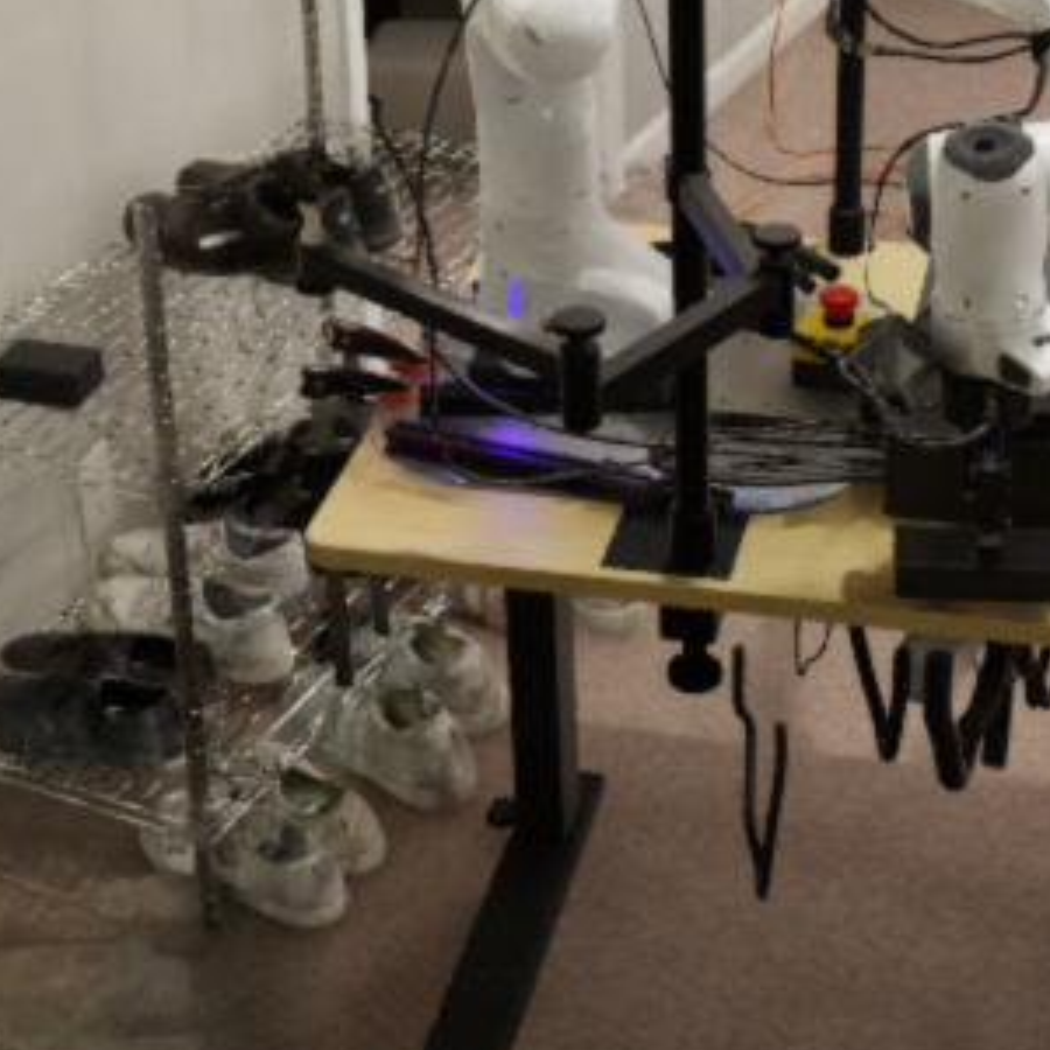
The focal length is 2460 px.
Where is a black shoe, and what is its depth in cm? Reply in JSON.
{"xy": [75, 712], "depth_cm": 275.5}
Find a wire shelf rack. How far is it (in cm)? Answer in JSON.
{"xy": [159, 341], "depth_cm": 239.2}
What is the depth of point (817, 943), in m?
2.71
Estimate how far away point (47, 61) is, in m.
2.86
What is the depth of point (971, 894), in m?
2.77
